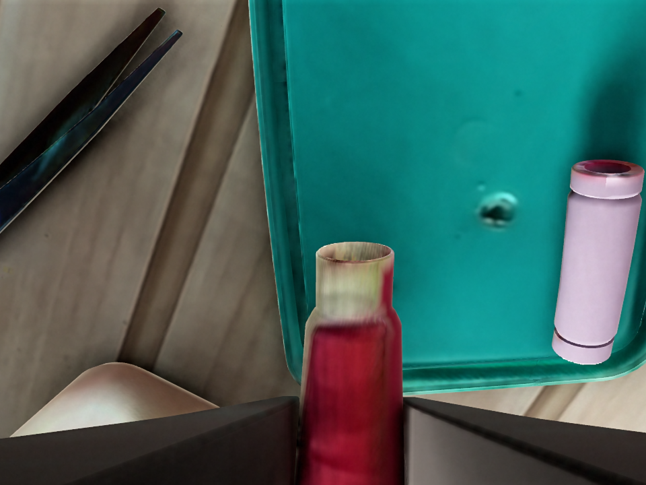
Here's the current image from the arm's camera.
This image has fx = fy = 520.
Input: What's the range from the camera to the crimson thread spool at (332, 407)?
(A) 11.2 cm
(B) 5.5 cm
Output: B
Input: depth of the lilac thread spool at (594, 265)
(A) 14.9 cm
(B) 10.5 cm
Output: B
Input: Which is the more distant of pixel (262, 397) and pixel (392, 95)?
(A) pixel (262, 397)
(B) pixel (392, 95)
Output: A
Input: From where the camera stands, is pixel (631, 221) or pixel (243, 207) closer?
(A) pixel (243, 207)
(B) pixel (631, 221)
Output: B
